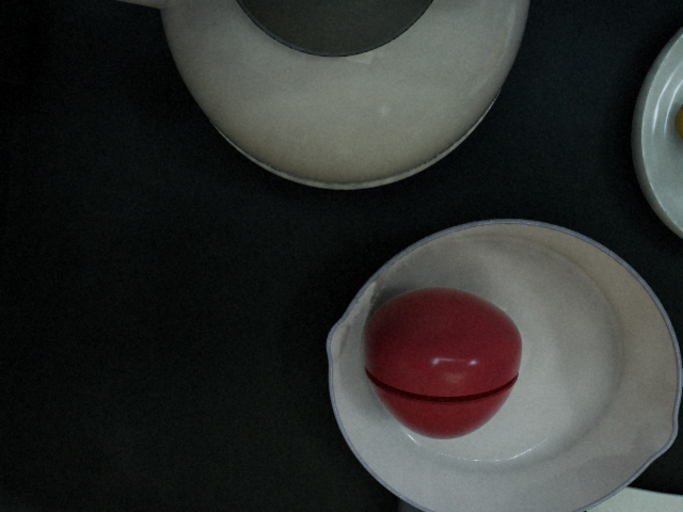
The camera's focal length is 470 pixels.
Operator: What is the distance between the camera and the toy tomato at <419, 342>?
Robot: About 0.145 m.
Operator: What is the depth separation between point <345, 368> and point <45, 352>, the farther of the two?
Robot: About 0.029 m.
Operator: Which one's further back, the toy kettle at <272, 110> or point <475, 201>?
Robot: Point <475, 201> is more distant.
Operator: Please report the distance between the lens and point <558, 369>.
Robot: Approximately 0.191 m.
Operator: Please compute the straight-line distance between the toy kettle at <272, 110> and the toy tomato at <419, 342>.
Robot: Roughly 0.081 m in a straight line.
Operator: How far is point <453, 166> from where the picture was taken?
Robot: About 0.189 m.
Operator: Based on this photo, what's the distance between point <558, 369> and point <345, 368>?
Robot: I get 0.087 m.
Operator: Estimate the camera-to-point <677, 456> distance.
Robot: It's about 0.204 m away.
